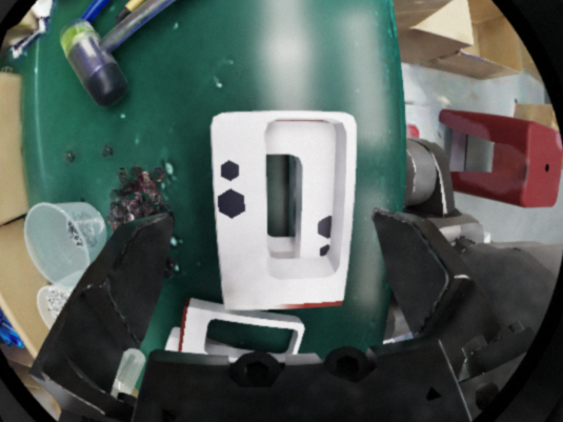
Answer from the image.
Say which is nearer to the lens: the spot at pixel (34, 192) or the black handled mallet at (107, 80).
the black handled mallet at (107, 80)
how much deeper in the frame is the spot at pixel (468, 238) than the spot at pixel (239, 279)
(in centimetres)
15.0 cm
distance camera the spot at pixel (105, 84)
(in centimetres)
13.8 cm
